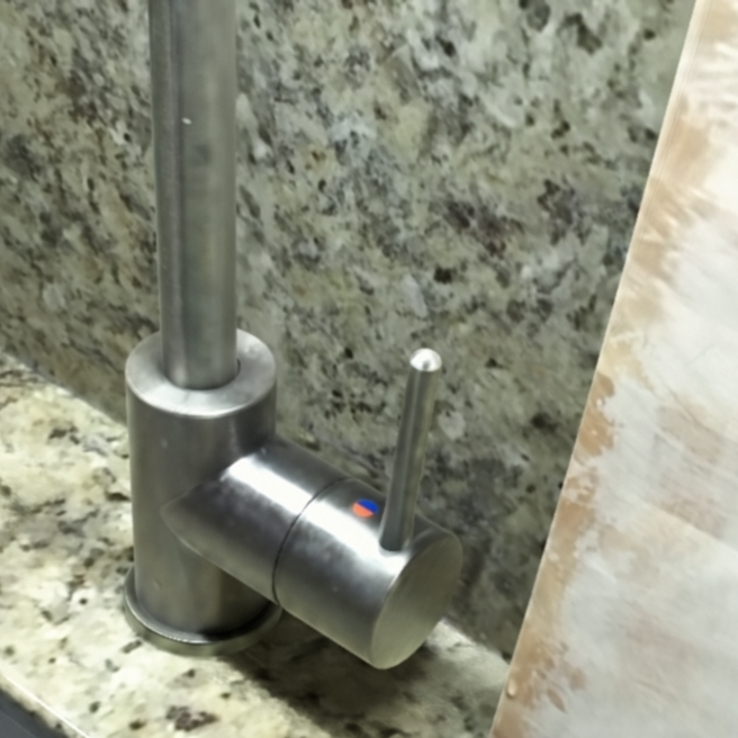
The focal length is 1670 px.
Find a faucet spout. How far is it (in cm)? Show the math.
Position in the image: (209, 53)
Endpoints: (154, 195), (236, 194)
Apparent size = √((236 - 154)² + (195 - 194)²) = 82 px
Actual size ≈ 2.4 cm
Depth = focal length × actual size / apparent size = 1670 × 2.4 / 82 = 48.9 cm
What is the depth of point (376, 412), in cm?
56.4
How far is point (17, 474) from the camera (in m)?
0.642
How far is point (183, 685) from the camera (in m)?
0.566
